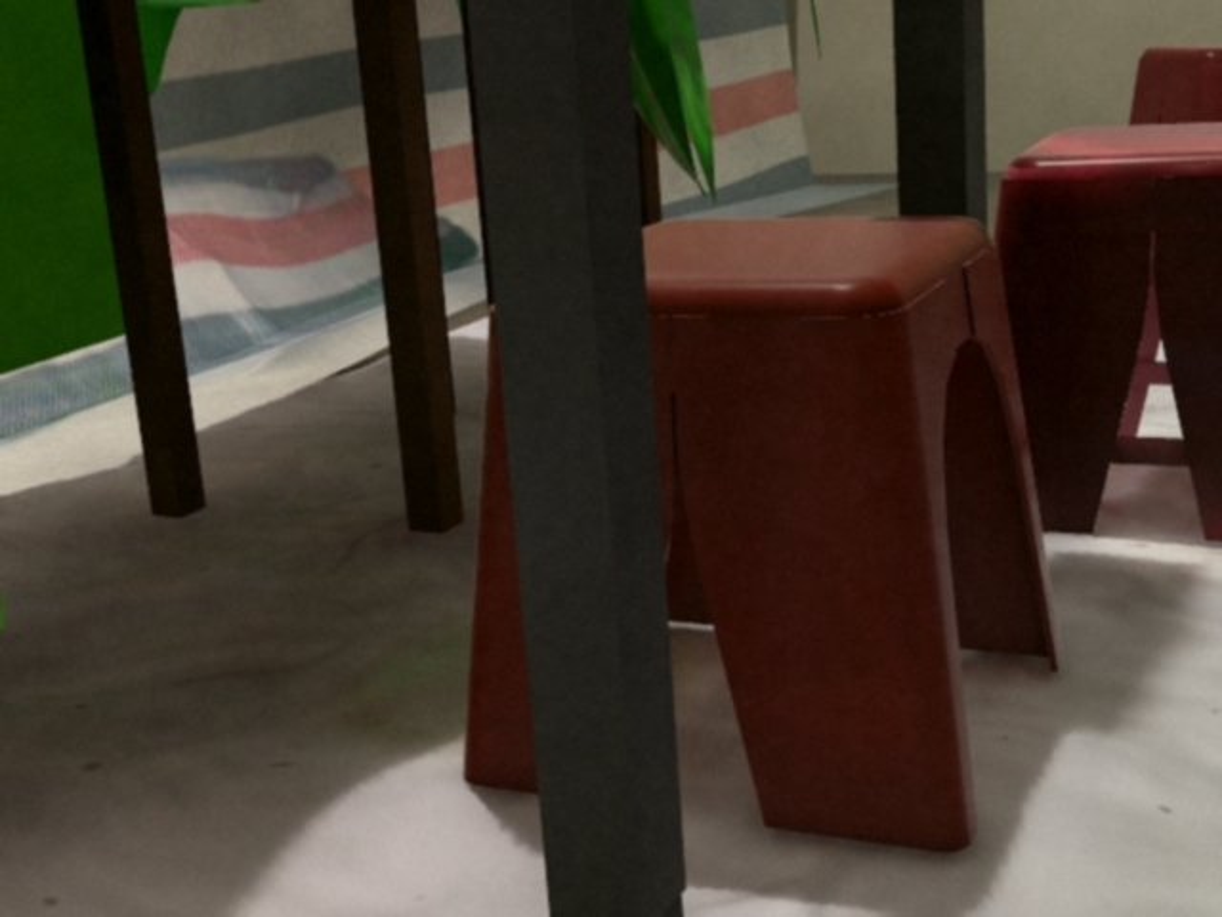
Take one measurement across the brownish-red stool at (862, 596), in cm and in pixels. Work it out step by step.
True span ≈ 30.8 cm
Endpoints: (837, 218), (879, 844)
Span in the image = √((879 - 837)² + (844 - 218)²) = 627 px
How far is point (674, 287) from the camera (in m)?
0.77
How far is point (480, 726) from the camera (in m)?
0.86
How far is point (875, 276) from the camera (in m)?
0.75
